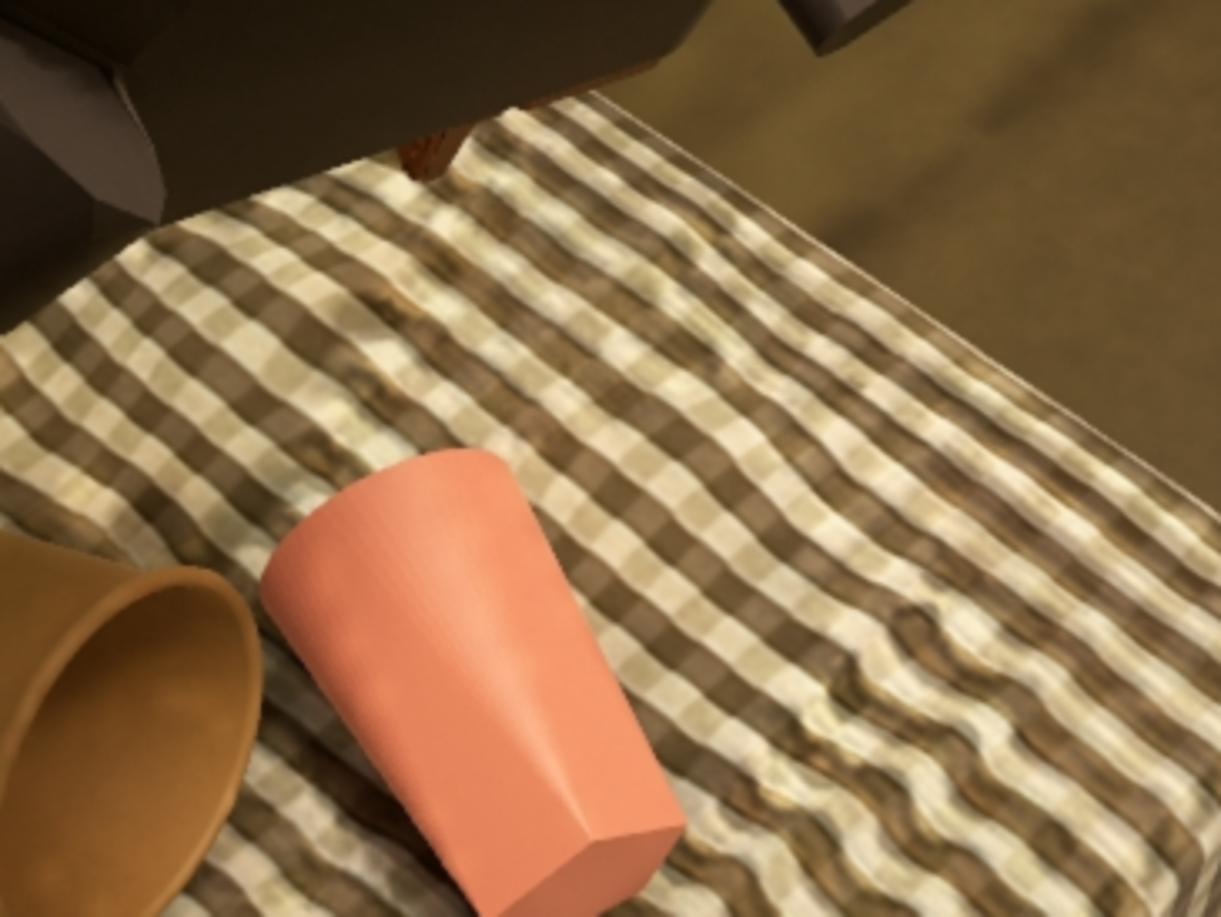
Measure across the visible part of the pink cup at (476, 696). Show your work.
Actual size ≈ 5.6 cm
Edges: (366, 752), (594, 638)
Size in the image = √((594 - 366)² + (752 - 638)²) = 255 px
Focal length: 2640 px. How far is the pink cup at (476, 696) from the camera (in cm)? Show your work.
Distance = focal length × actual size / size in the image = 2640 × 5.6 / 255 = 58.0 cm
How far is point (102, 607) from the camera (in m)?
0.544
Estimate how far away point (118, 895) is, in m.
0.596
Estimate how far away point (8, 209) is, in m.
0.195
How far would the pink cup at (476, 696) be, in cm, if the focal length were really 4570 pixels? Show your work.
Distance = focal length × actual size / size in the image = 4570 × 5.6 / 255 = 100.4 cm
